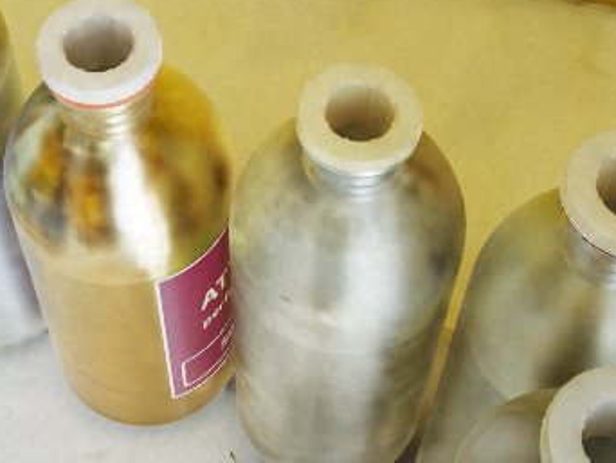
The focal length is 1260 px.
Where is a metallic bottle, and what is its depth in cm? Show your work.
Location: (317, 328)
Opposite edges: (232, 289), (453, 289)
Size in the image = 453 - 232 = 221 px
Actual size ≈ 6.8 cm
Depth = focal length · actual size / size in the image = 1260 · 6.8 / 221 = 38.8 cm
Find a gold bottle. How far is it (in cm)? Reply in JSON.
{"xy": [114, 233], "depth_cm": 37.4}
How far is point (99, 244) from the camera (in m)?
0.377
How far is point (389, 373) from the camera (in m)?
0.396
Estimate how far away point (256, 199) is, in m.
0.362
